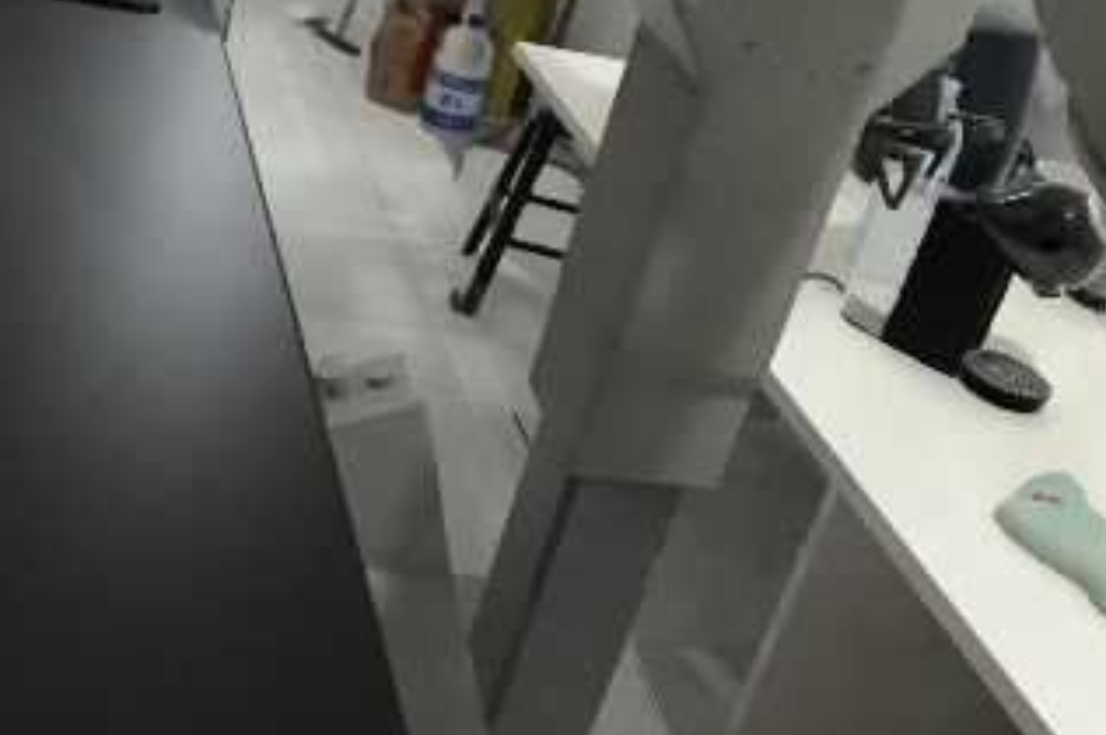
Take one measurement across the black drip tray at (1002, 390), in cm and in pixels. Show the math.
Actual size ≈ 10.1 cm
Edge pixels: (962, 361), (1045, 403)
Apparent size = √((1045 − 962)² + (403 − 361)²) = 93 px
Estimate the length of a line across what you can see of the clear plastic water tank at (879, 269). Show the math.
Actual size ≈ 19.4 cm
Edge pixels: (855, 321), (925, 178)
Apparent size = √((925 − 855)² + (321 − 178)²) = 159 px
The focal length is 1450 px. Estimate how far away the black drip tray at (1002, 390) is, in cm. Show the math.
Depth = focal length × actual size / apparent size = 1450 × 10.1 / 93 = 157.5 cm
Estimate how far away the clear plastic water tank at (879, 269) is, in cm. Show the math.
Depth = focal length × actual size / apparent size = 1450 × 19.4 / 159 = 176.9 cm
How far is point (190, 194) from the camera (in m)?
1.047
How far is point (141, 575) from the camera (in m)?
0.664
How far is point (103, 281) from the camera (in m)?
0.898
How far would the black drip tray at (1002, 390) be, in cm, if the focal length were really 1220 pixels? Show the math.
Depth = focal length × actual size / apparent size = 1220 × 10.1 / 93 = 132.5 cm
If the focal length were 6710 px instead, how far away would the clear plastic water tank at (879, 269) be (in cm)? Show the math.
Depth = focal length × actual size / apparent size = 6710 × 19.4 / 159 = 818.7 cm
